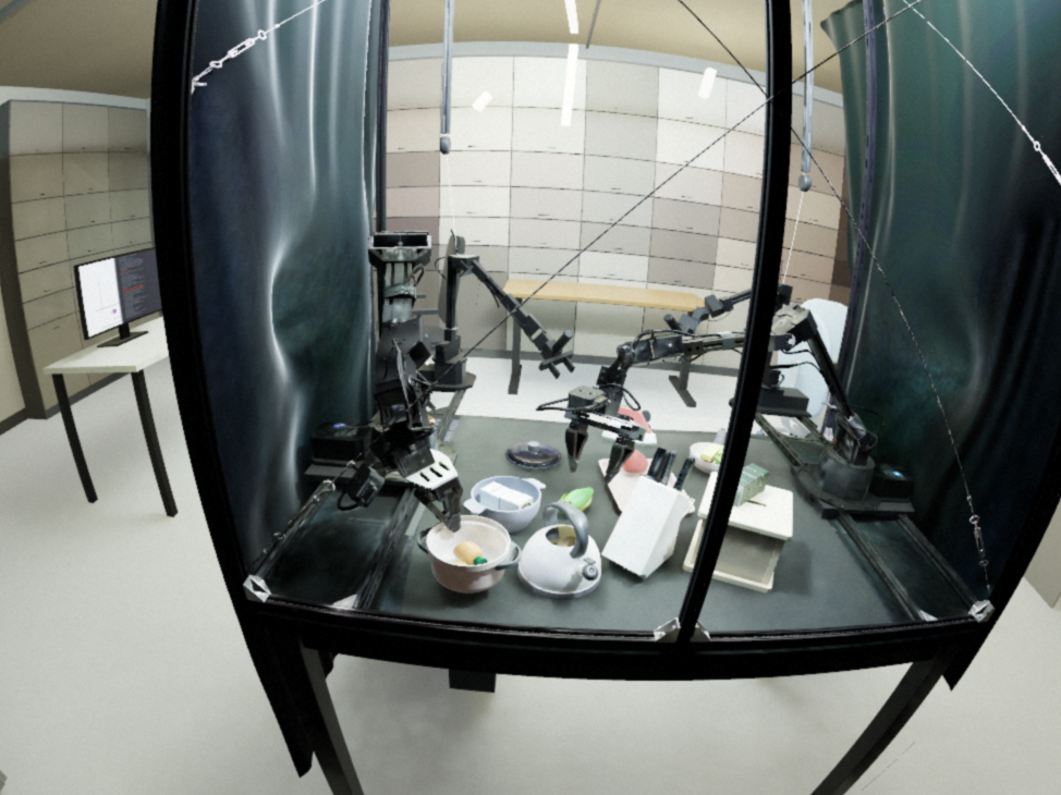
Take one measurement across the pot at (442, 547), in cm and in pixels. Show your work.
True size ≈ 12.0 cm
Edge pixels: (432, 571), (507, 532)
Size in the image = sqrt((507 - 432)^2 + (571 - 532)^2) = 85 px
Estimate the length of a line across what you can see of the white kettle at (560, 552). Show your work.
True size ≈ 11.7 cm
Edge pixels: (530, 537), (601, 573)
Size in the image = sqrt((601 - 530)^2 + (573 - 537)^2) = 80 px
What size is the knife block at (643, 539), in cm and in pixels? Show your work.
True size ≈ 13.7 cm
Edge pixels: (629, 570), (669, 487)
Size in the image = sqrt((669 - 629)^2 + (570 - 487)^2) = 92 px
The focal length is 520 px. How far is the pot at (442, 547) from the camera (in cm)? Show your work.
Depth = focal length * true size / size in the image = 520 * 12.0 / 85 = 73.4 cm
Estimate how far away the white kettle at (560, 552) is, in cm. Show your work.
Depth = focal length * true size / size in the image = 520 * 11.7 / 80 = 76.0 cm
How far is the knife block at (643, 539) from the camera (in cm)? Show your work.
Depth = focal length * true size / size in the image = 520 * 13.7 / 92 = 77.4 cm
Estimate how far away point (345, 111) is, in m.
0.876
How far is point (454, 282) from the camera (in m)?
1.379
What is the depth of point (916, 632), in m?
0.598
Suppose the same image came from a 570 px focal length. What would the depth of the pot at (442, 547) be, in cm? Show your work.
Depth = focal length * true size / size in the image = 570 * 12.0 / 85 = 80.5 cm
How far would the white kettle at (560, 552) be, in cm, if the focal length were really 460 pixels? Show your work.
Depth = focal length * true size / size in the image = 460 * 11.7 / 80 = 67.3 cm
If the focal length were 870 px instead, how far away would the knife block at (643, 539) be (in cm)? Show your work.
Depth = focal length * true size / size in the image = 870 * 13.7 / 92 = 129.6 cm
